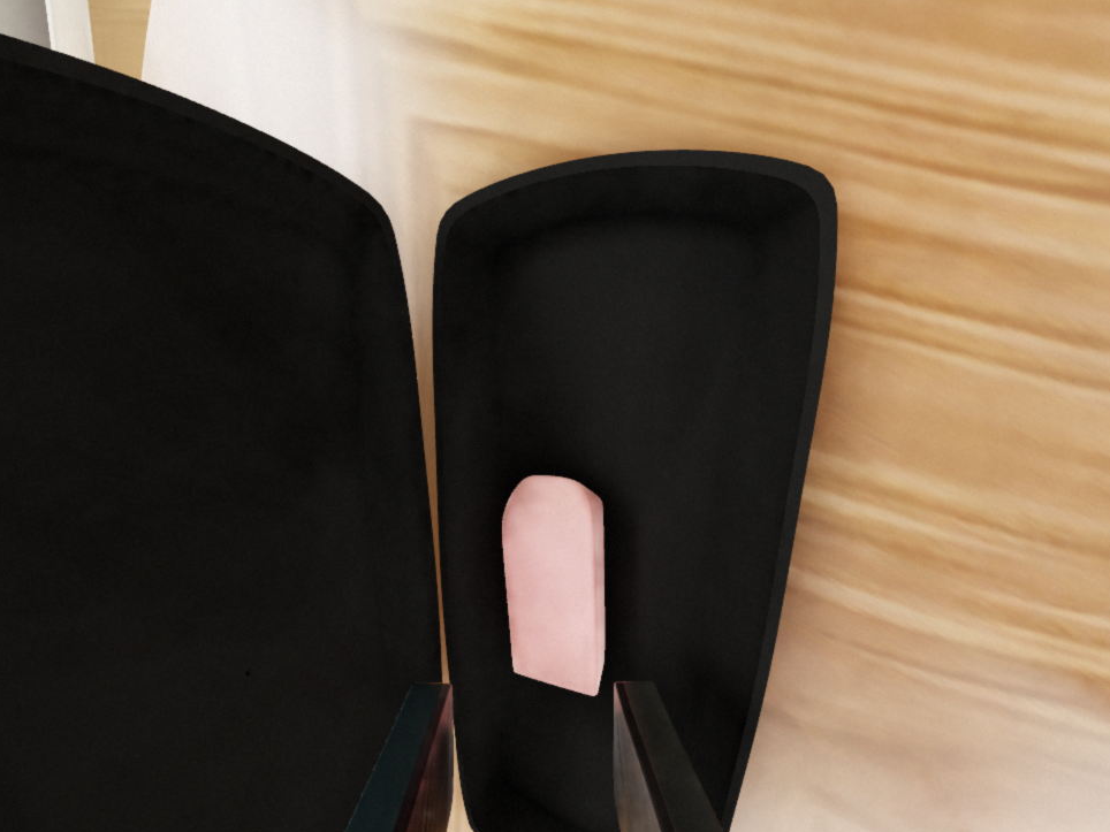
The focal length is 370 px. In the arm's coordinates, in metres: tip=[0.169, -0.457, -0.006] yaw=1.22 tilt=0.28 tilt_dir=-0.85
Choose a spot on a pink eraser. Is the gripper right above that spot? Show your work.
Pink eraser: at (560, 556)
Going straight down, the gripper lands at: (547, 653)
Offset right in the picture ≈ 0.003 m
Offset up in the picture ≈ 0.024 m
Picture right, in the arm's axes = (cos(yaw), sin(yaw)) = (cos(1.22), sin(1.22)) = (0.344, 0.939)
Picture up, in the arm's axes = (-sin(yaw), cos(yaw)) = (-0.939, 0.344)
Move = offset right × picture right + offset up × picture up = 0.003 × (0.344, 0.939) + 0.024 × (-0.939, 0.344) = (-0.022, 0.011) m
Goal = tip + move = (0.169, -0.457) + (-0.022, 0.011) = (0.147, -0.446) m
Distance to move = √((-0.022)² + 0.011²) = 0.025 m
Lined up (within 0.02 m)? 0.025 ≥ 0.02, so no
